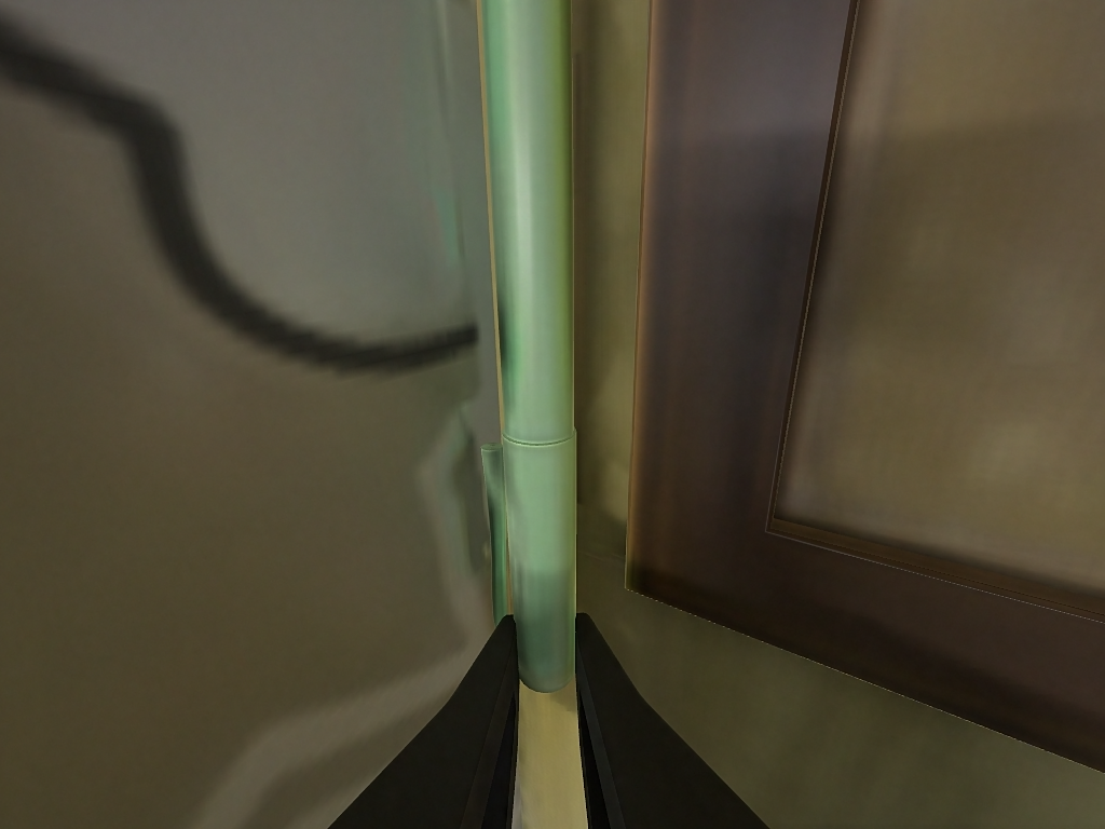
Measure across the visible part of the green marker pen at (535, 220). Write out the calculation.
Real size ≈ 1.3 cm
Edges: (492, 222), (574, 220)
Size in pixels = √((574 - 492)² + (222 - 220)²) = 82 px
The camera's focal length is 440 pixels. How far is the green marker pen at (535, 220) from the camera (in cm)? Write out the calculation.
Depth = focal length × real size / size in pixels = 440 × 1.3 / 82 = 7.0 cm
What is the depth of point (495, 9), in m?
0.058
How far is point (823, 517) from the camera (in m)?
0.074
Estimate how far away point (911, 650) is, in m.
0.068
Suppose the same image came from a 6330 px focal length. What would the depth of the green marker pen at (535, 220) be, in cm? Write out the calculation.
Depth = focal length × real size / size in pixels = 6330 × 1.3 / 82 = 100.4 cm
